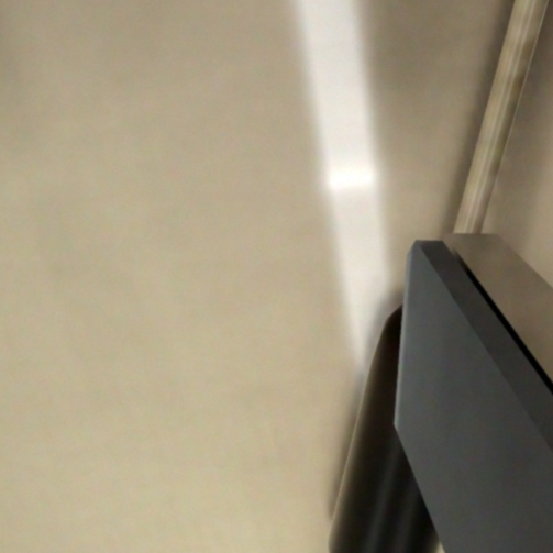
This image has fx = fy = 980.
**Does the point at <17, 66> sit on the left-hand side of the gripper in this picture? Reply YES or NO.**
YES

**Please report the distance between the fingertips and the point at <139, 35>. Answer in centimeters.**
3.7 centimeters.

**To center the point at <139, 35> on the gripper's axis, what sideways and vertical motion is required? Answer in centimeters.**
Left: 0.3 centimeters / up: 1.7 centimeters.

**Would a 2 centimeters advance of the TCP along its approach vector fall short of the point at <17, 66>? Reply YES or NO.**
YES

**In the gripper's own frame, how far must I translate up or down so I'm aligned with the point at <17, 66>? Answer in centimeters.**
Up: 1.4 centimeters.

